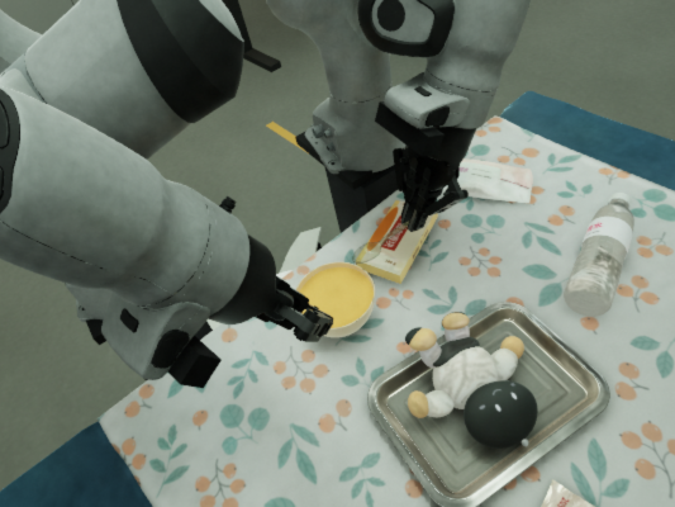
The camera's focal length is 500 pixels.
Input: So how far away from us is the clear plastic bottle near <600, 263> in this picture?
1) 14.8 cm
2) 31.4 cm
3) 66.5 cm
4) 140.8 cm
Output: 3
Input: Judge whether pixel <457, 84> lies more than 110 cm away from the camera.
1) No
2) Yes
Output: 1
Input: From the camera, how far is pixel <518, 162>?
1) 90.3 cm
2) 54.8 cm
Output: 1
Input: What distance is there between the clear plastic bottle near <600, 263> and pixel <147, 107>?
1) 59.4 cm
2) 38.4 cm
3) 91.9 cm
4) 142.3 cm
Output: 1
Input: What's the distance between pixel <321, 259> and pixel <518, 162>?
1) 39.8 cm
2) 21.2 cm
Output: 1
Input: Pixel <205, 330> or pixel <134, 0>: which one is farther away from the camera?
1) pixel <134, 0>
2) pixel <205, 330>
Output: 2
Input: From this vantage point, how far off is pixel <343, 195>?
1) 103.7 cm
2) 151.0 cm
Output: 1
